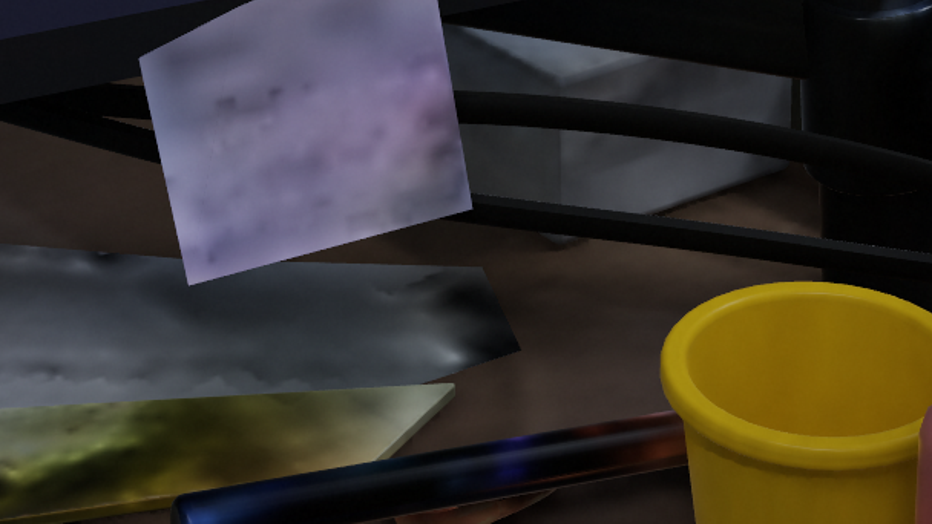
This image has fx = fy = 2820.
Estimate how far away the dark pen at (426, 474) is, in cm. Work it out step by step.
True size ≈ 1.5 cm
Edge pixels: (423, 452), (433, 510)
Apparent size = √((433 − 423)² + (510 − 452)²) = 59 px
Distance from the camera = focal length × true size / apparent size = 2820 × 1.5 / 59 = 71.7 cm
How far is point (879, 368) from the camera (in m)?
0.738
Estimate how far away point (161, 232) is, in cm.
88.7
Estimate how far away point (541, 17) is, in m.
0.806
